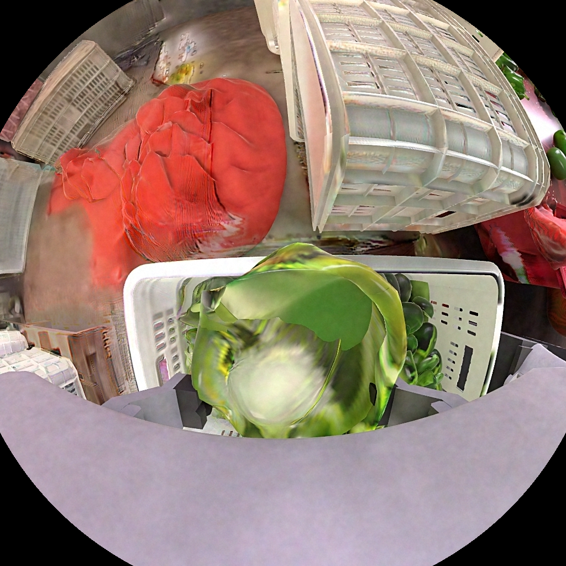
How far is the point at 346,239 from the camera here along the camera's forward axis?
0.478 metres

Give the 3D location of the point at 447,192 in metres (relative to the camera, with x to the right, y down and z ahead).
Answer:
(0.196, -0.107, 0.196)

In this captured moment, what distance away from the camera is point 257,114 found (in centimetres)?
44.5

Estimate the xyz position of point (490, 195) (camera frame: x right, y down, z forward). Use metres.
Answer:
(0.239, -0.101, 0.159)

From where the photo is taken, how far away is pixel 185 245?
0.426m

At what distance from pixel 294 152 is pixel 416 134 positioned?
408mm

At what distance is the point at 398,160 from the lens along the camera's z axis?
0.481ft

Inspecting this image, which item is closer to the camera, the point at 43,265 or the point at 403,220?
the point at 403,220

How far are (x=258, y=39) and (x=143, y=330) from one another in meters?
0.988

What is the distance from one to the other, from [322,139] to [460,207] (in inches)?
8.38

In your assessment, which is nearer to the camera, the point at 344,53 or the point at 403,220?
the point at 344,53

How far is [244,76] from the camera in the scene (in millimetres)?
464

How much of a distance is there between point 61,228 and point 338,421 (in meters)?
1.010

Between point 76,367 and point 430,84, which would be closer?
point 430,84

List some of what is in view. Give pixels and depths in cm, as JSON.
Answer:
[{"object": "cut green pepper", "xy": [300, 381], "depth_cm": 7.3}, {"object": "red bag", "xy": [168, 197], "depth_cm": 38.8}]

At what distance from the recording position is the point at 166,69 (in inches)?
18.51

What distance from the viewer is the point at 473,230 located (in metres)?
0.457

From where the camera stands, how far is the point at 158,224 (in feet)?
1.326
